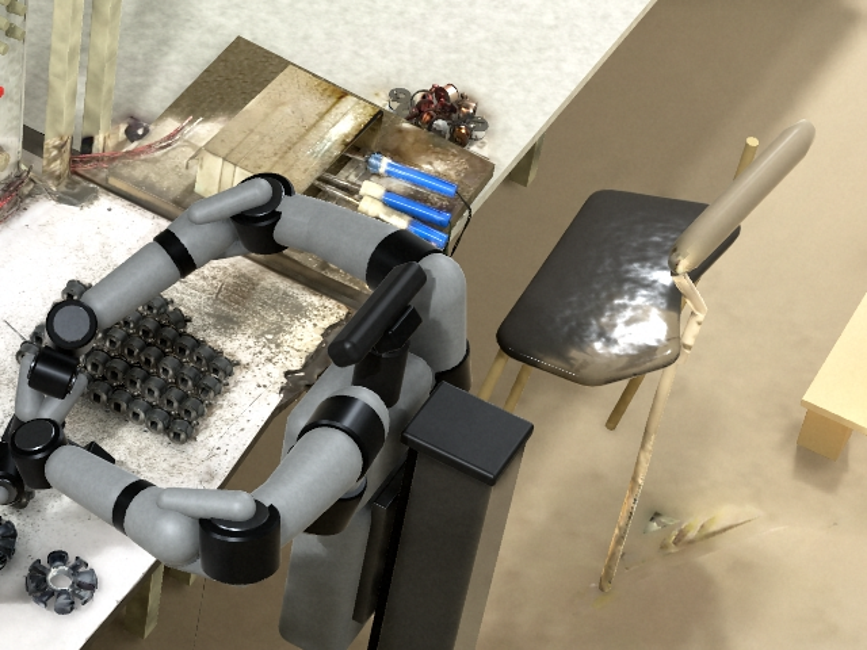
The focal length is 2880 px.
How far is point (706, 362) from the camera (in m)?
5.338
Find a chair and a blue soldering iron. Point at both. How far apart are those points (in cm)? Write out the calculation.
Chair: at (580, 293), depth ≈ 453.0 cm
Blue soldering iron: at (397, 172), depth ≈ 422.0 cm
Gap across the image ≈ 33.3 cm
Depth gap = 453.0 − 422.0 = 31.0 cm
Distance = √(gap across the image² + depth gap²) = √(33.3² + 31.0²) = 45.5 cm
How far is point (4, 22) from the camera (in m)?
3.837
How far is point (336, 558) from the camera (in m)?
3.516
